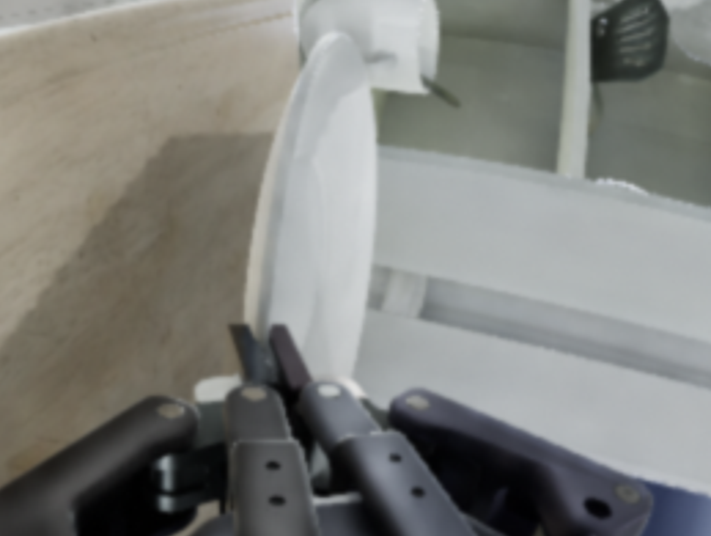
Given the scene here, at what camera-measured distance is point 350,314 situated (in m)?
0.32

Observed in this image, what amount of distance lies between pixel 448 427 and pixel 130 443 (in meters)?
0.06

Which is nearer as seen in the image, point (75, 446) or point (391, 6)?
point (75, 446)

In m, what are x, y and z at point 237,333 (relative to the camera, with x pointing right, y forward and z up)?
(-0.030, 0.154, -0.017)

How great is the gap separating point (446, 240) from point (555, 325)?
0.746 feet

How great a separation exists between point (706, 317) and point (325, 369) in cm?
49.0

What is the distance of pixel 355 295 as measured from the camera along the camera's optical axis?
318mm

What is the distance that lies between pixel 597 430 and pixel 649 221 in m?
0.33

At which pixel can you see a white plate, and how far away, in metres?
(300, 182), 0.235 metres

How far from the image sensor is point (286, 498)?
3.37 inches

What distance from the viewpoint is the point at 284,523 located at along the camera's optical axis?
80 millimetres

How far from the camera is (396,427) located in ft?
0.41

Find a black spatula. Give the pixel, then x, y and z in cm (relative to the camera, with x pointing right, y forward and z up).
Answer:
(599, 70), at (22.2, 49.8, 17.1)

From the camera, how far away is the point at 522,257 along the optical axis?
59.9cm

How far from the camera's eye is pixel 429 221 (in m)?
0.58

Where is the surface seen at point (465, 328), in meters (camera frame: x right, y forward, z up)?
(0.141, 0.771, -0.073)

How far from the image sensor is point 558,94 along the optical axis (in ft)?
2.57

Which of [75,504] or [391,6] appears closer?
[75,504]
